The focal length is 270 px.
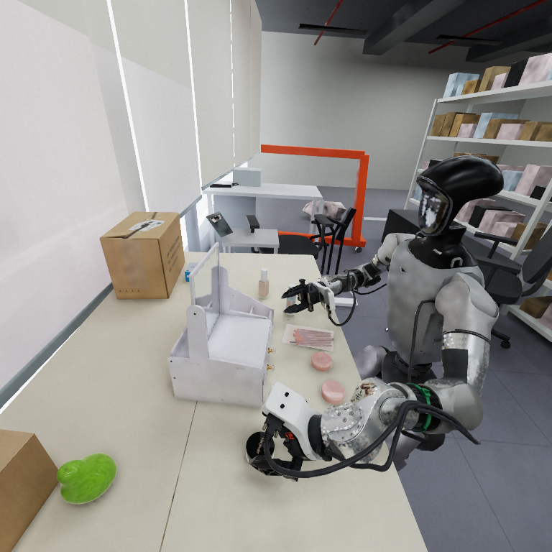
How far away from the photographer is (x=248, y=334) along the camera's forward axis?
1.988 feet

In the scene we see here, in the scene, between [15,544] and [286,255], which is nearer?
[15,544]

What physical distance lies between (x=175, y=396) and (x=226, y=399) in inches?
4.58

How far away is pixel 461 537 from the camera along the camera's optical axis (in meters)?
1.00

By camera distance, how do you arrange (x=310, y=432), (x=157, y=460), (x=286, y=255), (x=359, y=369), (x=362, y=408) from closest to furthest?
(x=362, y=408)
(x=310, y=432)
(x=157, y=460)
(x=359, y=369)
(x=286, y=255)

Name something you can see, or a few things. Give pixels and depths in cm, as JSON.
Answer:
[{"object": "large brown cardboard box", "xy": [148, 266], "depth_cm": 84.7}, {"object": "white makeup organizer", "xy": [241, 327], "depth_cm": 62.6}, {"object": "round pink disc", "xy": [319, 358], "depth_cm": 68.9}, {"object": "green pear", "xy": [93, 469], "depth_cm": 41.4}]

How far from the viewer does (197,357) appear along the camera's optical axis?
519mm

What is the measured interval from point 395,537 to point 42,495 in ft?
1.78

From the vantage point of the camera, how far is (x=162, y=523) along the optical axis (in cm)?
40.2

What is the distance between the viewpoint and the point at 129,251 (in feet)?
2.68

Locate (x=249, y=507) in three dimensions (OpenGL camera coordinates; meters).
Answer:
(-0.042, -0.369, -0.425)

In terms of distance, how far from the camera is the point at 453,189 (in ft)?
1.56

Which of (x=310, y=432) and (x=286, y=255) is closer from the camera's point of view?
(x=310, y=432)

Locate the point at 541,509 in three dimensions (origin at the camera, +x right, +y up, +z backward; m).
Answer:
(1.091, -0.958, -1.094)

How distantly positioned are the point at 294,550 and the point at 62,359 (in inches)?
25.75

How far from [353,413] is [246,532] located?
0.26m

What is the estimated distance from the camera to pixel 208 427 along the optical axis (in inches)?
21.03

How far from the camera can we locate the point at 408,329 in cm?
62.6
